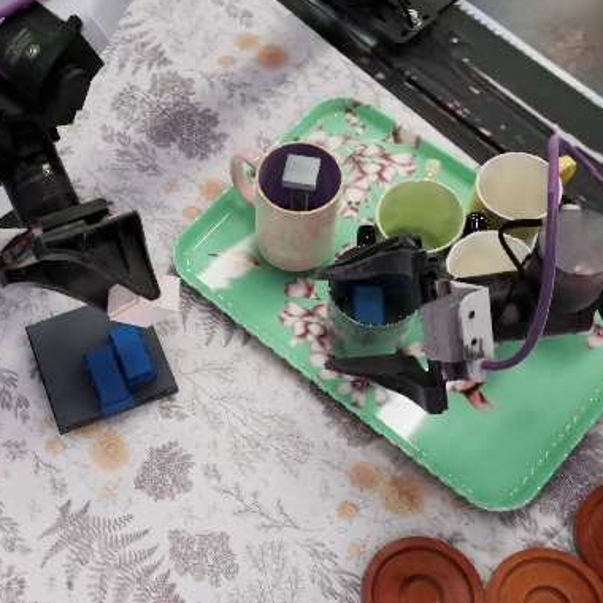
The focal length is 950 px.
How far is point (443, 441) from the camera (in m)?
0.92
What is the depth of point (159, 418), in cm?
96.2
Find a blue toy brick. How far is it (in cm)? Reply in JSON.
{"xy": [107, 389], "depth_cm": 94.2}
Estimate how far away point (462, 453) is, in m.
0.92
